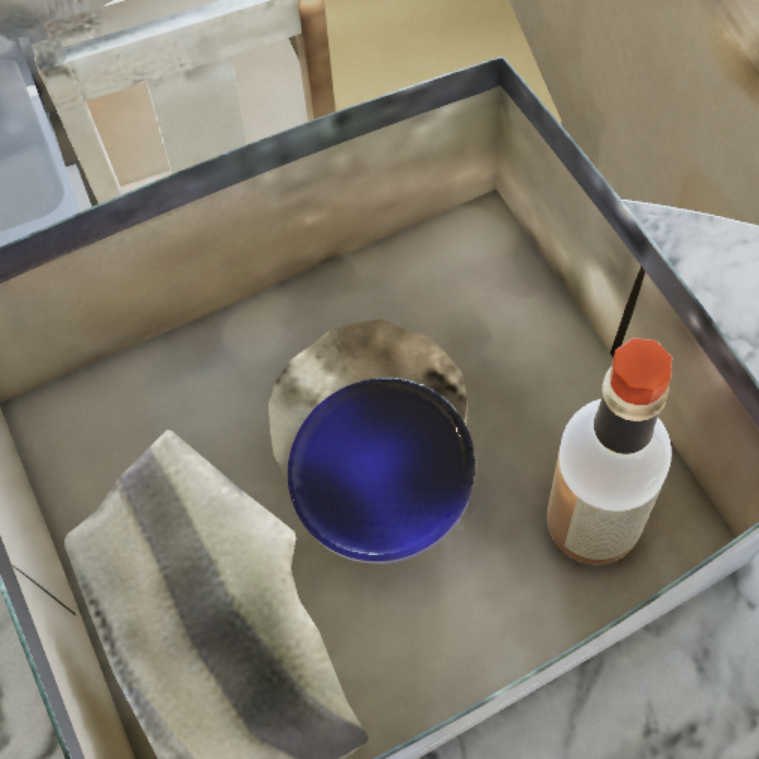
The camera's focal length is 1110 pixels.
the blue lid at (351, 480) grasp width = 0.087 m.
